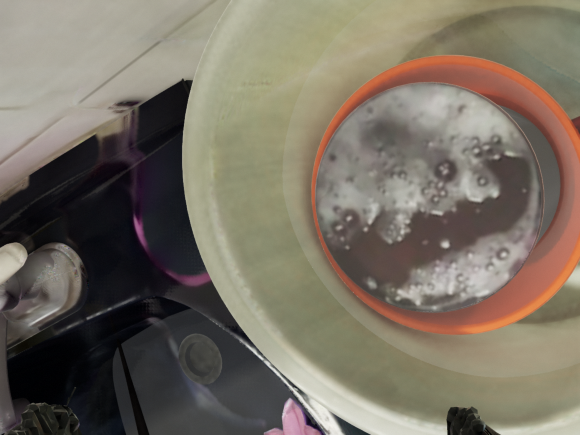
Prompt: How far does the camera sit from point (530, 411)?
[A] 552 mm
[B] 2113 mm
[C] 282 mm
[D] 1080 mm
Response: [C] 282 mm

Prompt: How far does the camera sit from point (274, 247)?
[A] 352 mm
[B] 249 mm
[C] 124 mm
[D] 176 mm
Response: [A] 352 mm

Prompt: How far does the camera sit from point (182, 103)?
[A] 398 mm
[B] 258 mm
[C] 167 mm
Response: [A] 398 mm

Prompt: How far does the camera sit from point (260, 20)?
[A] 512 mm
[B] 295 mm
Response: [B] 295 mm

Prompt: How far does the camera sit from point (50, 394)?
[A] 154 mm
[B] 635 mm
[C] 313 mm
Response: [B] 635 mm

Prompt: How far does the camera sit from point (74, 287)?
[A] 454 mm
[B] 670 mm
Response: [A] 454 mm

